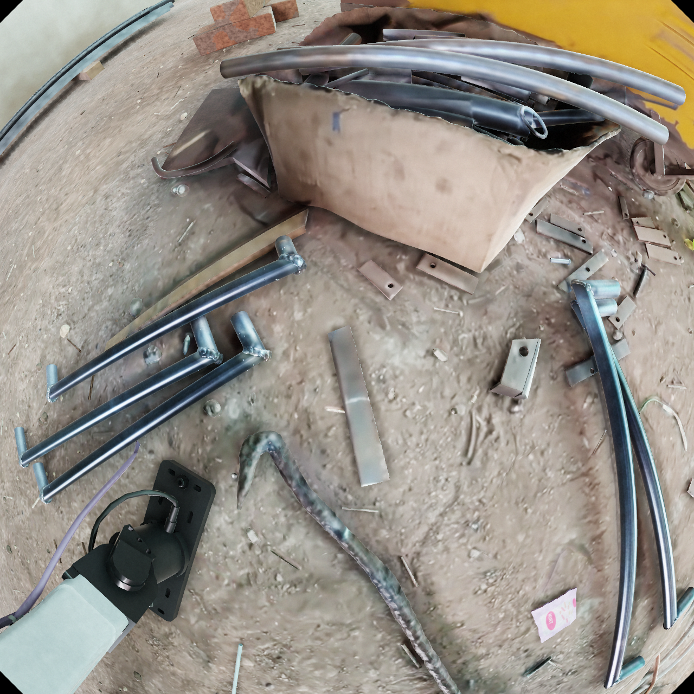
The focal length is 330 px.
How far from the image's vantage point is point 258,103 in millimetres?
284

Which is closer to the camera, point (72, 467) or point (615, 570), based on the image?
point (615, 570)

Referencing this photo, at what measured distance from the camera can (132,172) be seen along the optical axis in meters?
0.463

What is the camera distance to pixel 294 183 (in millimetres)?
345

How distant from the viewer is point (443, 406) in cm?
28.7

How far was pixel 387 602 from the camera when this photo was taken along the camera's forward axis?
23.0 centimetres

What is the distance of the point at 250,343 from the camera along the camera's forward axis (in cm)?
31.0

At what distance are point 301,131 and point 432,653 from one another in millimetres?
516

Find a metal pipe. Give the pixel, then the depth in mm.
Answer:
(244, 287), 309 mm

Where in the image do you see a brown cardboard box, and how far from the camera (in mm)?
(419, 161), 221 mm

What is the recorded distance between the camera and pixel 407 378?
0.984 ft

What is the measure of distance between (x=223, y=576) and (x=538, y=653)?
352 millimetres

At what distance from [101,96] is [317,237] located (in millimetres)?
1075

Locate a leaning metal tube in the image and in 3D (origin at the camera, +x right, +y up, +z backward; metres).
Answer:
(588, 103), at (0.241, 0.243, -0.198)

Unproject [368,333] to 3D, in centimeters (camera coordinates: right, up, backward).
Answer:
(2.1, 1.3, -31.7)

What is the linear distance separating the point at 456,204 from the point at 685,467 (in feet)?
1.320

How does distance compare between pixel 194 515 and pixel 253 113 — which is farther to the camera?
pixel 253 113

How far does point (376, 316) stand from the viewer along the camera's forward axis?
0.320 meters

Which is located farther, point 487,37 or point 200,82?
point 200,82

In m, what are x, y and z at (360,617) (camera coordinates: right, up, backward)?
(0.013, -0.263, -0.243)
